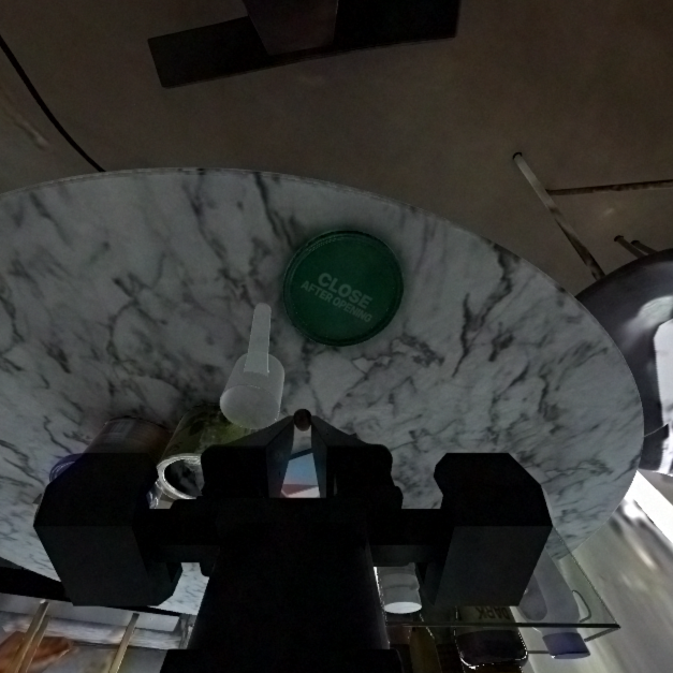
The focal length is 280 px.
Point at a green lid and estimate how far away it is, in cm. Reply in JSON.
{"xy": [334, 276], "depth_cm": 19.9}
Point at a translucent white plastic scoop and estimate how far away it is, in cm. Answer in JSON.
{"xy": [244, 391], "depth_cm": 25.8}
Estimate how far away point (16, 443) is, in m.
0.326
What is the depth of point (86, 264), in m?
0.201
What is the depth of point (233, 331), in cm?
23.2
